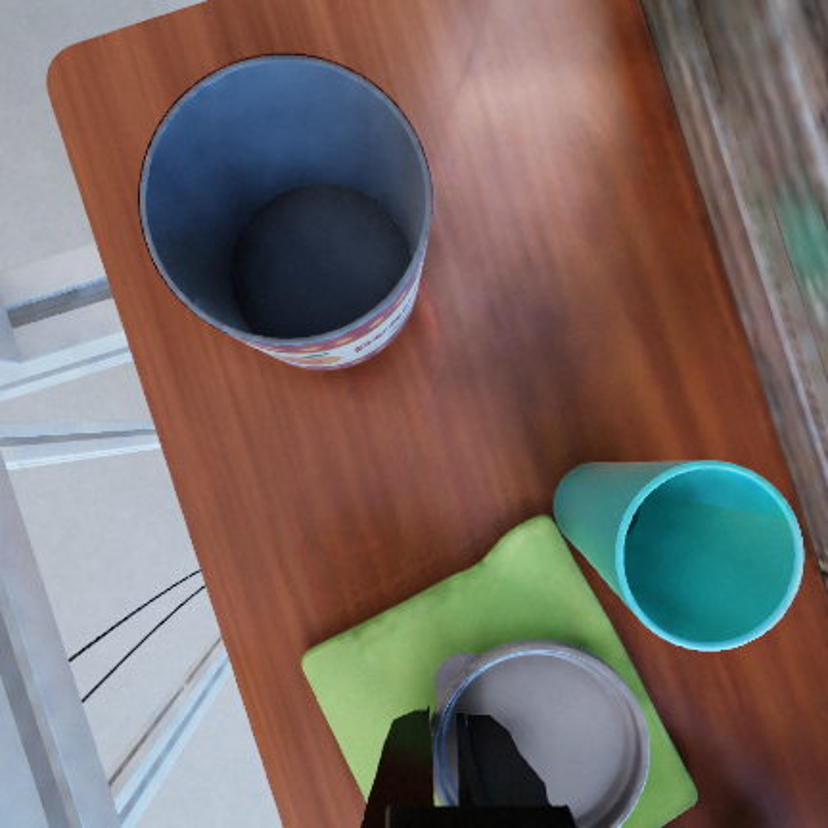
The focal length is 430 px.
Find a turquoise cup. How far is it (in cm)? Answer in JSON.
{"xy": [690, 566], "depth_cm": 11.8}
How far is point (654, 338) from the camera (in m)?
0.147
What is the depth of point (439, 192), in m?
0.146
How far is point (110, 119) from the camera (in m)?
0.144
